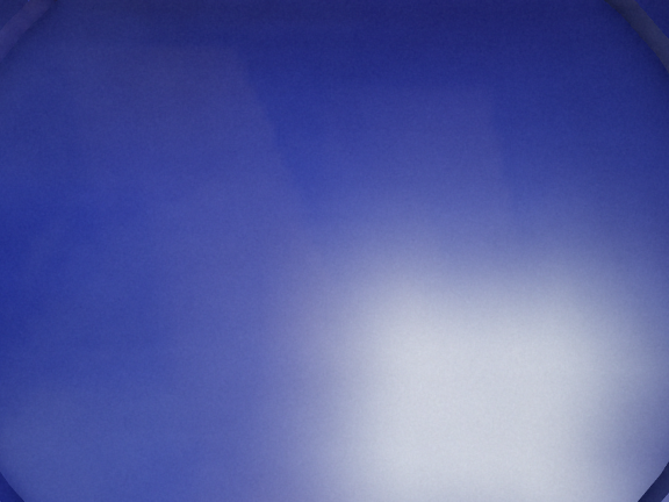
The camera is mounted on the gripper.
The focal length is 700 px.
- Measure how far the spot at pixel (84, 265) and the spot at pixel (646, 459) are from each other. Report lengths in m. Digits only.
= 0.051
- the camera and the spot at pixel (268, 294) more than 0.073 meters apart? Write 1 for yes and 0 for no.
= 0
- Estimate how far from the lens the spot at pixel (483, 358) is. Report lengths in m. Digits only.
= 0.058
